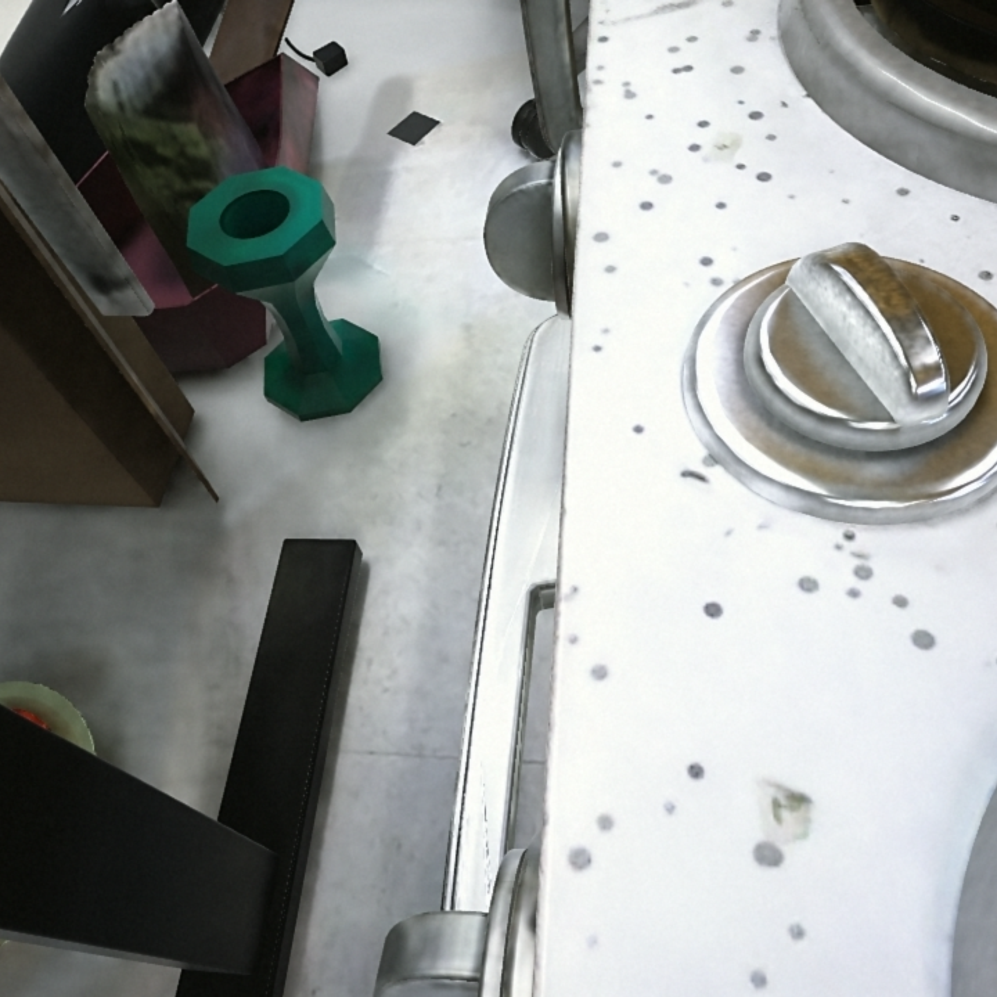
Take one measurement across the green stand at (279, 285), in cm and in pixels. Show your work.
Real size ≈ 24.4 cm
Edges: (242, 174), (324, 418)
Apparent size = √((324 - 242)² + (418 - 174)²) = 257 px
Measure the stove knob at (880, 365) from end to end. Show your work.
Real size ≈ 3.5 cm
Edges: (765, 300), (966, 415)
Apparent size = √((966 - 765)² + (415 - 300)²) = 232 px
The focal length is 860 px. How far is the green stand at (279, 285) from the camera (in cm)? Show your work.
Distance = focal length · real size / apparent size = 860 · 24.4 / 257 = 81.6 cm
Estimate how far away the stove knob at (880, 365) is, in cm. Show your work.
Distance = focal length · real size / apparent size = 860 · 3.5 / 232 = 13.0 cm
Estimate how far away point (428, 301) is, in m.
0.968
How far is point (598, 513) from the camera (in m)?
0.135
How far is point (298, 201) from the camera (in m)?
0.755
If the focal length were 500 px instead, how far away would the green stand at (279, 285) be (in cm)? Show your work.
Distance = focal length · real size / apparent size = 500 · 24.4 / 257 = 47.5 cm
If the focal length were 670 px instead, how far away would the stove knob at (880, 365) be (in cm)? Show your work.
Distance = focal length · real size / apparent size = 670 · 3.5 / 232 = 10.1 cm
